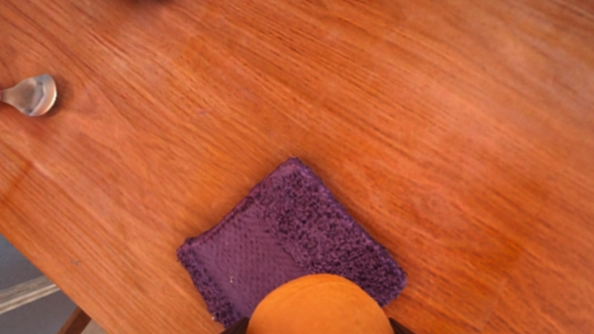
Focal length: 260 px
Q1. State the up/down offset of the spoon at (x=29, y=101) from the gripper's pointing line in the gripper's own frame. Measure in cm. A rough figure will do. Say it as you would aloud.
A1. up six centimetres

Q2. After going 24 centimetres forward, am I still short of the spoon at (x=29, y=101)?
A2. no

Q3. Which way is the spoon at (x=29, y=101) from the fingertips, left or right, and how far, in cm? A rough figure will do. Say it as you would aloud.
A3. left twenty-two centimetres

